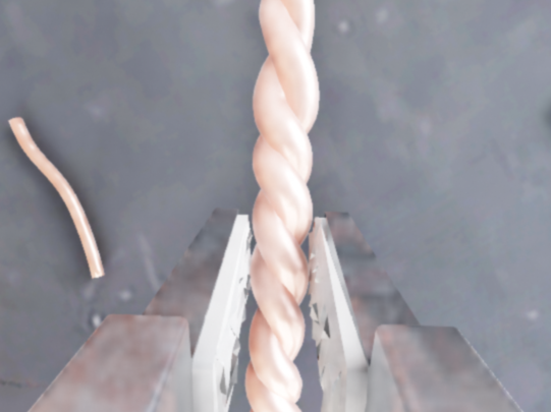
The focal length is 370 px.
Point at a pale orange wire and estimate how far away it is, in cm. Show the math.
Location: (74, 209)
Endpoints: (19, 118), (104, 274)
Span in pixels = √((104 - 19)² + (274 - 118)²) = 178 px
Actual span ≈ 5.3 cm
Depth = focal length · actual span / span in pixels = 370 · 5.3 / 178 = 11.0 cm
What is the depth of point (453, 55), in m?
0.112
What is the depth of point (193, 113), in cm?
11.3
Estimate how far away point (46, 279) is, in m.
0.116
